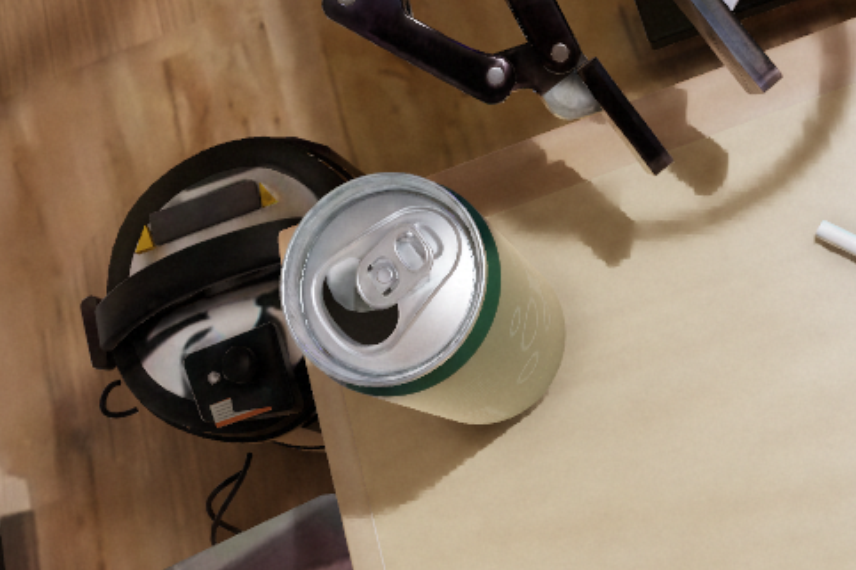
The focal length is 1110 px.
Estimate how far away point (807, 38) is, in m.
0.381
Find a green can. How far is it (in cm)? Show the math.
Location: (407, 288)
Edges: (342, 386), (497, 231)
Size in pixels = sqrt((497 - 342)**2 + (386 - 231)**2) = 219 px
Actual size ~ 5.4 cm
Distance from the camera = focal length * actual size / size in pixels = 1110 * 5.4 / 219 = 27.4 cm
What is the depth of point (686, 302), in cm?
36.0
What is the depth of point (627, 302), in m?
0.365
